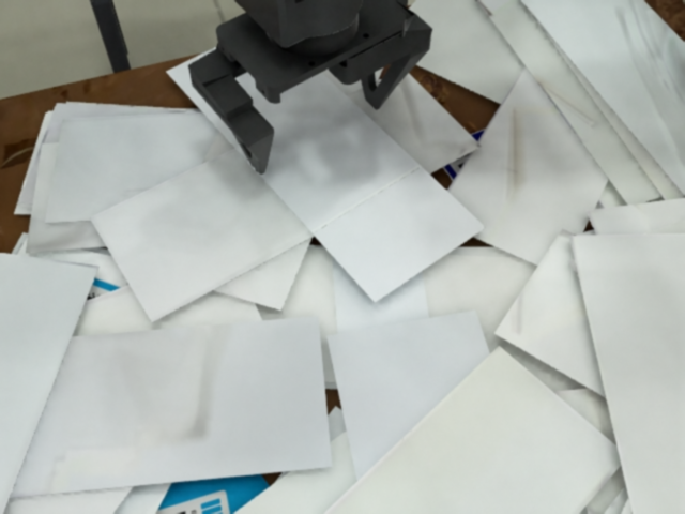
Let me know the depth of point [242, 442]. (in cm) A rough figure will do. 44 centimetres
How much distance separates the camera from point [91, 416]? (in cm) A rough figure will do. 44 centimetres
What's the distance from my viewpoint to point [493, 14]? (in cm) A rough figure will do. 64 centimetres
